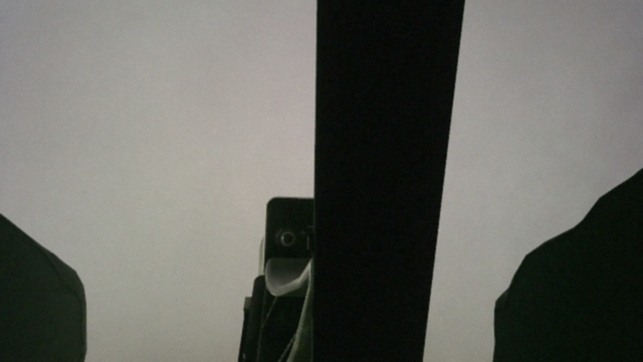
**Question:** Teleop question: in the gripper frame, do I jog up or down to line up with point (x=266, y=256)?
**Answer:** Down.

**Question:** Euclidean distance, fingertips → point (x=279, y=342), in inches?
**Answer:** 8.4 inches.

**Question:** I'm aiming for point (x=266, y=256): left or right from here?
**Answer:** Left.

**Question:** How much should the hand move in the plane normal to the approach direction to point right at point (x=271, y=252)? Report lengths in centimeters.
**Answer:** Left by 1.9 centimeters / down by 12.6 centimeters.

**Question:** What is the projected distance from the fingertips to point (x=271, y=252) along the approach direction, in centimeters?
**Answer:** 24.4 centimeters.

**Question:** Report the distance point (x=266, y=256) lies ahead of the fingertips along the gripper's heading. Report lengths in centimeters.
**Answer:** 24.3 centimeters.

